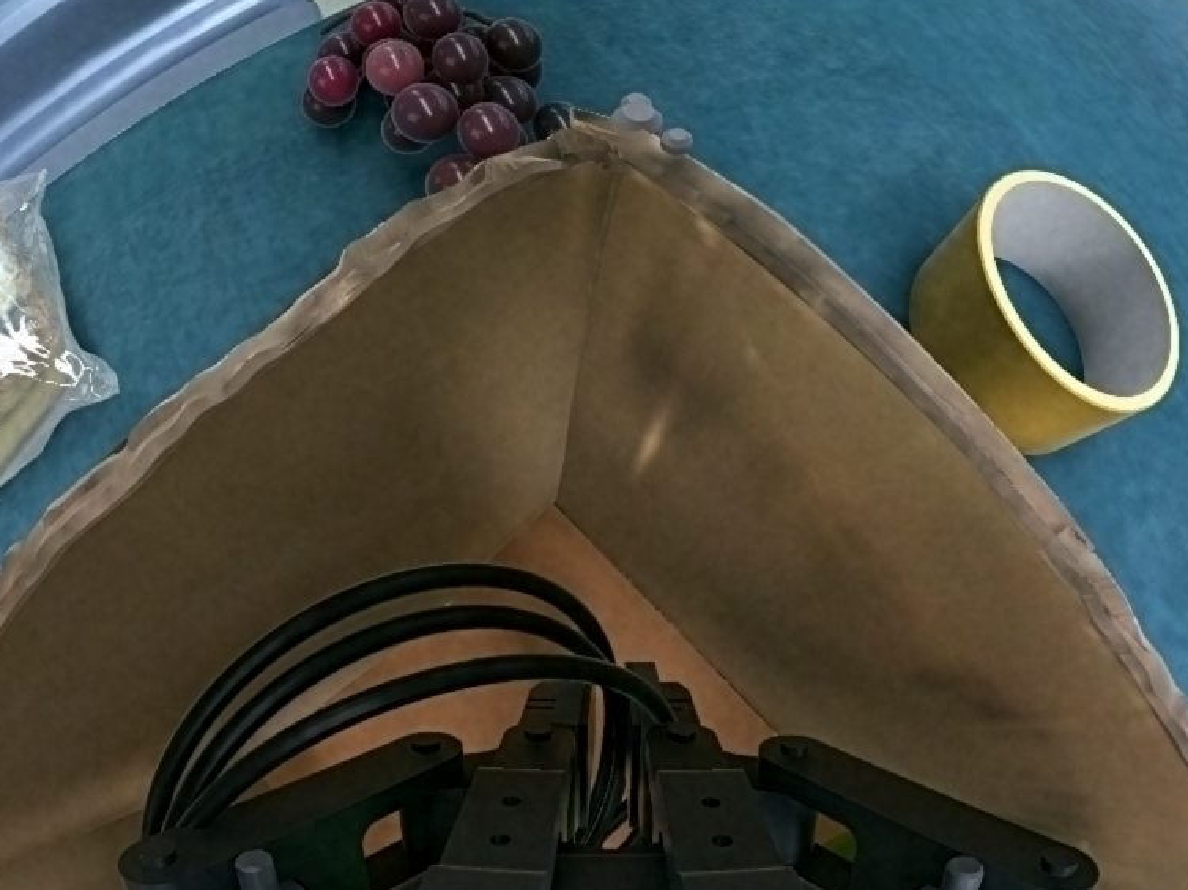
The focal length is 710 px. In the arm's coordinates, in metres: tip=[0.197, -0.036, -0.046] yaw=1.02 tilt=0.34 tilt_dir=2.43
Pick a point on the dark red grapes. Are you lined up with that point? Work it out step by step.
Dark red grapes: at (413, 21)
Going straight down, the gripper lands at: (600, 700)
Gap right in the image ≈ -0.063 m
Gap up in the image ≈ 0.207 m
Image right, in the arm's axes = (cos(yaw), sin(yaw)) = (cos(1.02), sin(1.02)) = (0.523, 0.852)
Image up, in the arm's axes = (-sin(yaw), cos(yaw)) = (-0.852, 0.523)
Move = gap right × image right + gap up × image up = -0.063 × (0.523, 0.852) + 0.207 × (-0.852, 0.523) = (-0.209, 0.055) m
New position = tip + move = (0.197, -0.036) + (-0.209, 0.055) = (-0.012, 0.019) m
Length of the move = √((-0.209)² + 0.055²) = 0.216 m
Lined up (within 0.02 m)? 0.216 ≥ 0.02, so no
